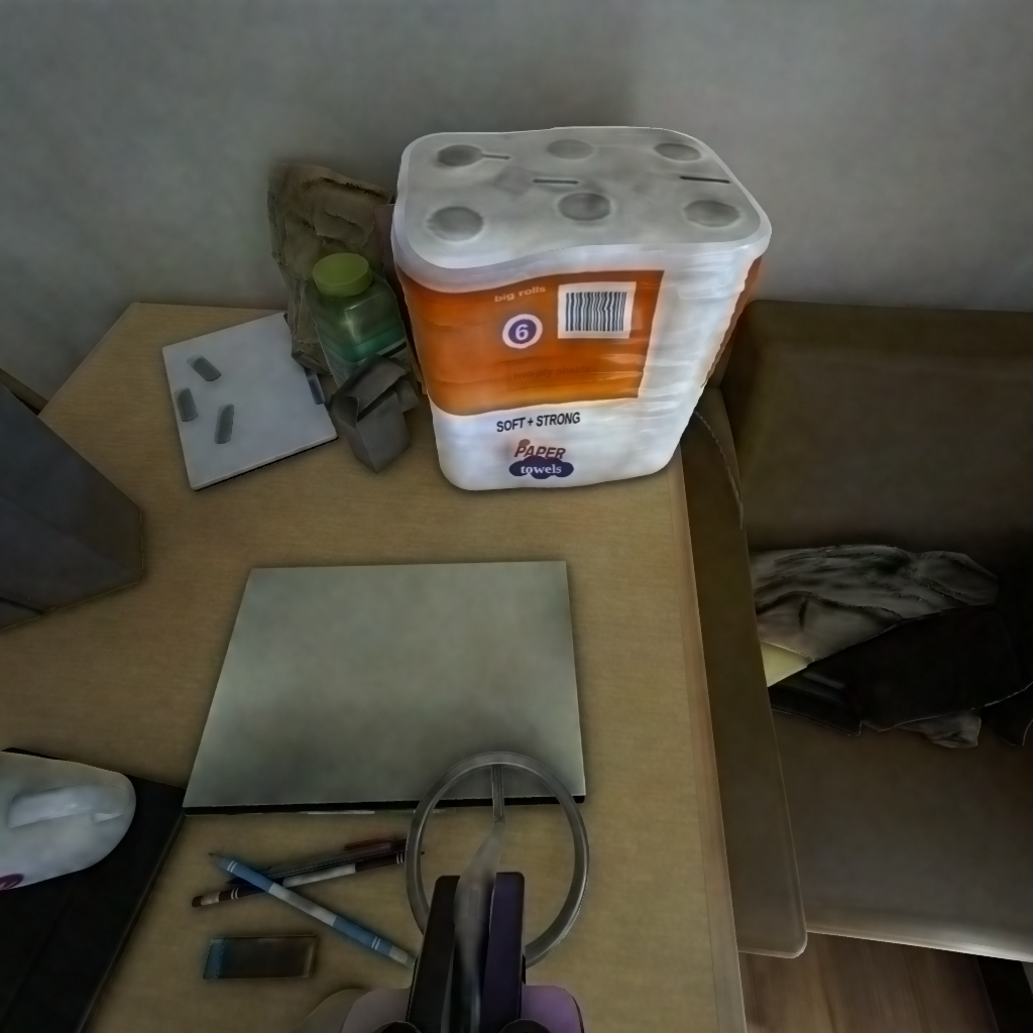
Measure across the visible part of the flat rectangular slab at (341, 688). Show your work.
True size ≈ 34.5 cm
Edge pixels: (215, 692), (575, 681)
Apparent size = sqrt((575 - 215)^2 + (692 - 681)^2) = 360 px
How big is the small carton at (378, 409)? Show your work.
True size ≈ 11.7 cm
Edge pixels: (348, 378), (411, 442)
Apparent size = sqrt((411 - 348)^2 + (442 - 378)^2) = 90 px
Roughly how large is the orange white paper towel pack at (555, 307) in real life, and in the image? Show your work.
True size ≈ 29.0 cm
Edge pixels: (409, 314), (748, 298)
Apparent size = sqrt((748 - 409)^2 + (314 - 298)^2) = 339 px
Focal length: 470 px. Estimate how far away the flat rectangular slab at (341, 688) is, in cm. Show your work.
Distance from the camera = focal length * true size / apparent size = 470 * 34.5 / 360 = 45.0 cm
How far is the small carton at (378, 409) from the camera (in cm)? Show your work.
Distance from the camera = focal length * true size / apparent size = 470 * 11.7 / 90 = 61.1 cm
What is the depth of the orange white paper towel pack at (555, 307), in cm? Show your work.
Distance from the camera = focal length * true size / apparent size = 470 * 29.0 / 339 = 40.2 cm
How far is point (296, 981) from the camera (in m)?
0.361
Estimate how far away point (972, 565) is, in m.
0.751
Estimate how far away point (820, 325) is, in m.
0.659
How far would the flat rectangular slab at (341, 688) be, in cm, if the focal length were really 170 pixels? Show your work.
Distance from the camera = focal length * true size / apparent size = 170 * 34.5 / 360 = 16.3 cm
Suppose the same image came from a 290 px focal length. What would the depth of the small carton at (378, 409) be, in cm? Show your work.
Distance from the camera = focal length * true size / apparent size = 290 * 11.7 / 90 = 37.7 cm
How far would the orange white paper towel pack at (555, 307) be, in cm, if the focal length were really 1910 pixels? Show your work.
Distance from the camera = focal length * true size / apparent size = 1910 * 29.0 / 339 = 163.4 cm
